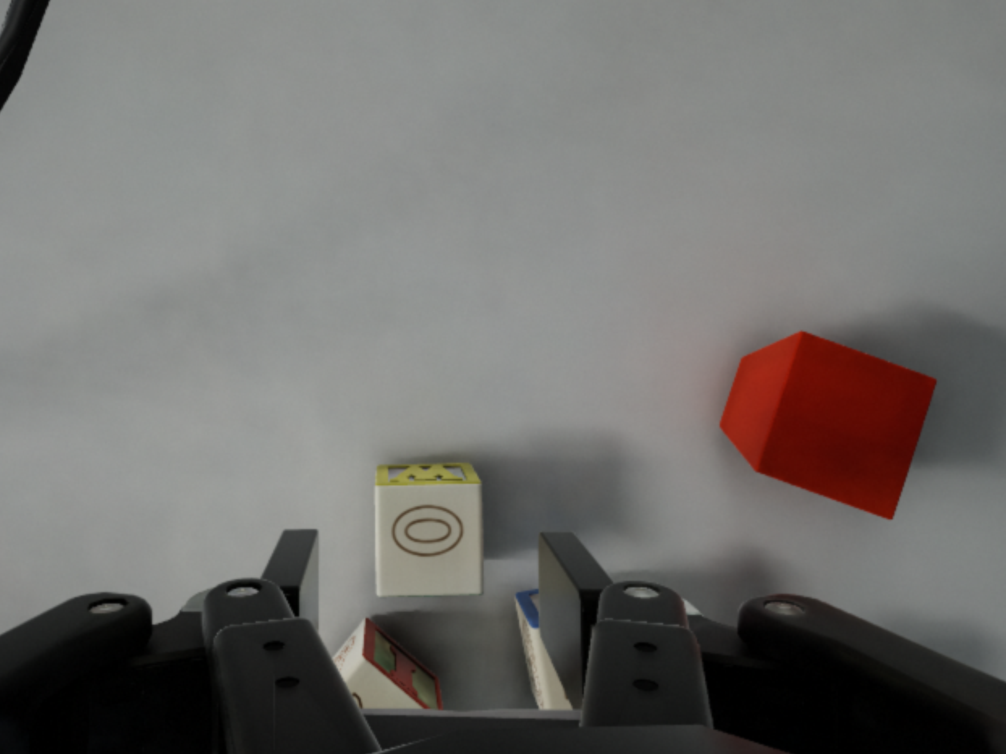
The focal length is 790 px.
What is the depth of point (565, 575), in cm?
13.5
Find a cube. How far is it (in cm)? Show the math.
Location: (414, 504)
Edges: (375, 529), (483, 529)
Apparent size = 483 - 375 = 108 px
Actual size: about 2.9 cm
Depth = focal length * actual size / apparent size = 790 * 2.9 / 108 = 21.2 cm
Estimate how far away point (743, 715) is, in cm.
10.5
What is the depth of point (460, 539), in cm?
21.5
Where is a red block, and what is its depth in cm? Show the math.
Location: (822, 426)
Edges: (799, 486), (849, 347)
Apparent size = sqrt((849 - 799)^2 + (486 - 347)^2) = 148 px
Actual size: about 4.1 cm
Depth = focal length * actual size / apparent size = 790 * 4.1 / 148 = 21.9 cm
